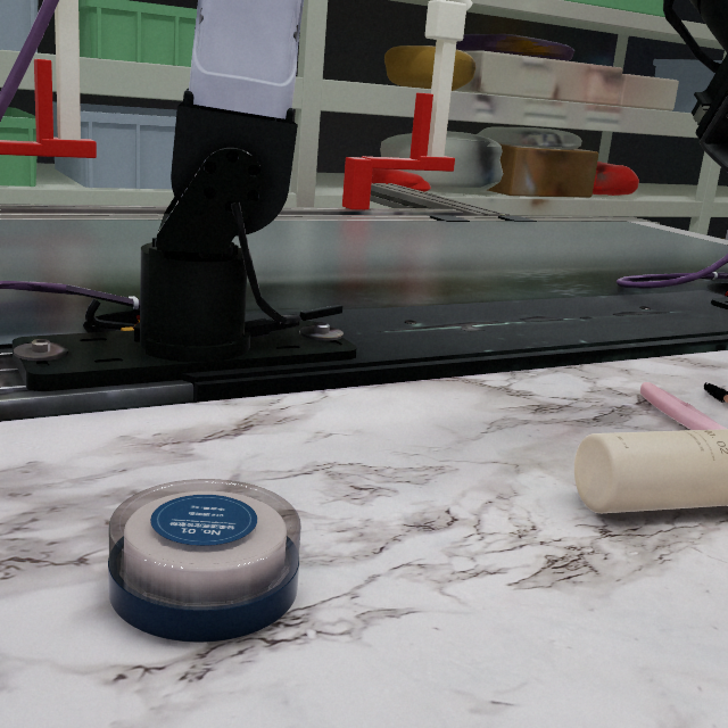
Determine whether the round pot at pixel (205,534) is located at a distance greater than 19 cm from the camera.
Yes.
Who's farther from the camera here, the bottle at pixel (697,461) or the pink stick at pixel (684,411)?
The pink stick.
distance camera the spot at pixel (230,272)
49.5 cm.
which is deeper the spot at pixel (675,264) or the spot at pixel (360,474)
The spot at pixel (675,264).
Looking at this photo, is the spot at pixel (644,514) or the spot at pixel (328,238) farther from where the picture was taken?
The spot at pixel (328,238).
At what distance from the camera does the spot at pixel (123,423) appear?
42.4 cm.
